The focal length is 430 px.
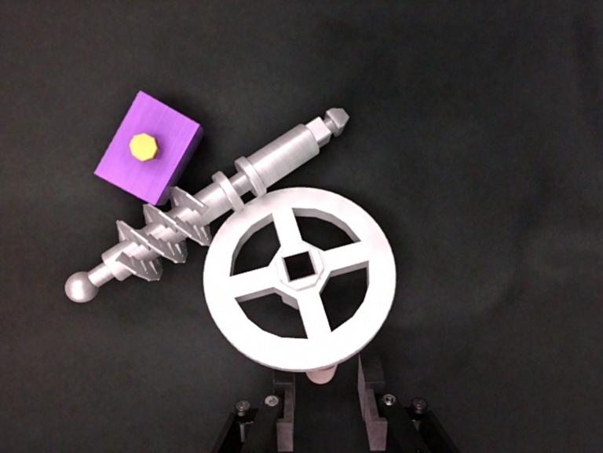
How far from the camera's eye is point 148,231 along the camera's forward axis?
0.516 feet

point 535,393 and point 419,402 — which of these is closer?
point 419,402

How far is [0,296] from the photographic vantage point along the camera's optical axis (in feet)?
0.563

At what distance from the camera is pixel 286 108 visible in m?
0.182

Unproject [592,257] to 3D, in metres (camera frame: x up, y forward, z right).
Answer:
(-0.015, 0.207, 0.139)

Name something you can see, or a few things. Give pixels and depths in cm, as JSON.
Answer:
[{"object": "handwheel", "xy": [296, 275], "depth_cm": 17.7}, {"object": "screw shaft", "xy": [292, 150], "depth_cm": 16.8}, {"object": "purple block", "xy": [148, 150], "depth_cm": 14.8}]

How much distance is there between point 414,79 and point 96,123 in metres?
0.134

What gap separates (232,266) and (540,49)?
16.8 cm

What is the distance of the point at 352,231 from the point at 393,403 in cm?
6.3

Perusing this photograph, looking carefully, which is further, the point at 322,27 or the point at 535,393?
the point at 535,393

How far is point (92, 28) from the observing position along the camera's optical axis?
6.66 inches

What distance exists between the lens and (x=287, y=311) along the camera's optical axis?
18.8 cm

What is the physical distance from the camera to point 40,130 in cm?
16.9

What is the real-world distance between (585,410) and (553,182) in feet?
0.372

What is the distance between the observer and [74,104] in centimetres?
17.0

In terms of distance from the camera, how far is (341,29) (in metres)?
0.182

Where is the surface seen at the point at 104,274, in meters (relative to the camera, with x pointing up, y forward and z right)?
(-0.017, 0.156, -0.071)

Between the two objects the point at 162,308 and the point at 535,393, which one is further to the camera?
the point at 535,393
